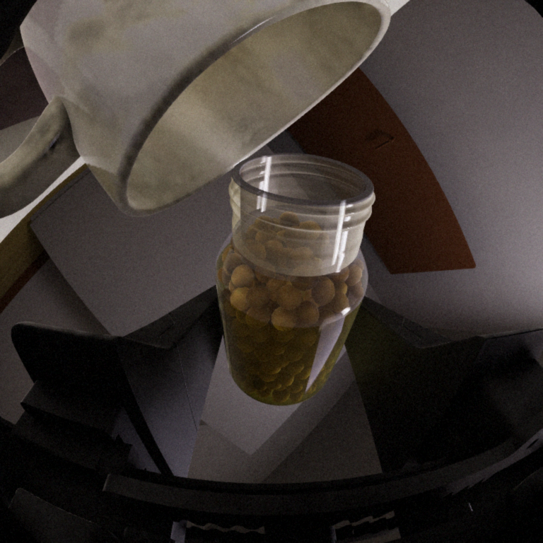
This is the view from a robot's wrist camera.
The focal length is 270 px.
How far off is the clear jar seen at column 280, row 307 from whoever took this picture in mm?
Answer: 64 millimetres
Could you estimate how much farther the surface at column 447, row 182 is from the camera than the surface at column 246, row 101 in mm?
Answer: 1261 millimetres
Tell me the distance between the camera and the surface at column 319, row 497. Use mm.
Answer: 26 millimetres
Find the depth of the surface at column 517, row 247. Use mm.
Answer: 1193 millimetres
Order the surface at column 406, row 117 and the surface at column 462, row 51 by distance to the camera: which is closest?
Answer: The surface at column 462, row 51
How long would a straight line from the surface at column 462, row 51 to the clear jar seen at column 280, row 307 be in mm?
Answer: 1521 millimetres
